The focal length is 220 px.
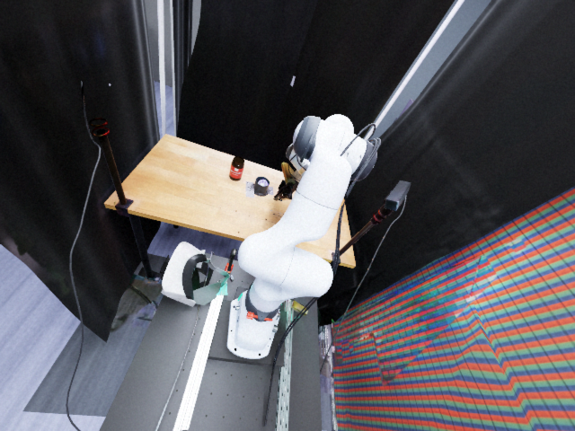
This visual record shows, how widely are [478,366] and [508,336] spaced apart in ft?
0.50

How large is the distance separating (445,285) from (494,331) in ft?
0.74

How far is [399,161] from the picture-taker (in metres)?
1.18

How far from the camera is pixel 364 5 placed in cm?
103.7

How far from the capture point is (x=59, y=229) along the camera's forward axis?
73.5 cm

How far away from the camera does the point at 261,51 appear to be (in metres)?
1.18

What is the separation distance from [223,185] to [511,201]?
120.2 centimetres

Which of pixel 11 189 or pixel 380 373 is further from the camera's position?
pixel 380 373

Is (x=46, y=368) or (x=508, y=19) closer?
(x=508, y=19)

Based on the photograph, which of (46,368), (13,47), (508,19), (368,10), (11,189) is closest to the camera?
(13,47)

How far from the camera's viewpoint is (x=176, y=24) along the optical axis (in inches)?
59.01

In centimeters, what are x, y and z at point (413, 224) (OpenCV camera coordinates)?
(60.8, 4.5, 104.6)

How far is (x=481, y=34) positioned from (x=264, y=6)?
986 millimetres

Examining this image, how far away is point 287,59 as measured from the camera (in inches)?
46.06

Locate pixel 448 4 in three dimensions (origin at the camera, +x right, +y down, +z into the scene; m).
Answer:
(0.728, -0.951, 0.981)

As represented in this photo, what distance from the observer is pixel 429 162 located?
1.00 metres

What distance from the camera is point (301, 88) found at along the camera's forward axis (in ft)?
4.37
